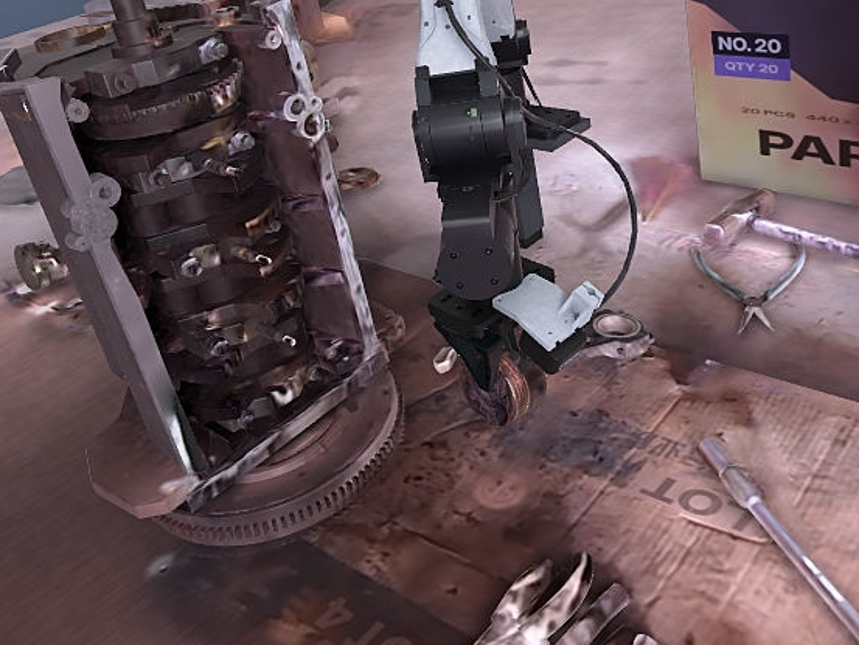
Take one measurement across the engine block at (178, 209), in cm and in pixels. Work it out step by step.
Physical size ~ 44.6 cm
Edge pixels: (109, 20), (297, 531)
Apparent size = sqrt((297 - 109)**2 + (531 - 20)**2) = 544 px
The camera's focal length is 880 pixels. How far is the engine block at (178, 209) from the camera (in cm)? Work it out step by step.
Depth = focal length * physical size / apparent size = 880 * 44.6 / 544 = 72.1 cm
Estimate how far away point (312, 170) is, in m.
0.784
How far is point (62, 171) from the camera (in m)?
0.614
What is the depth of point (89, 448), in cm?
79.6
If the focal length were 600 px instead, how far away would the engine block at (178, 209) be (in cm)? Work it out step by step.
Depth = focal length * physical size / apparent size = 600 * 44.6 / 544 = 49.2 cm
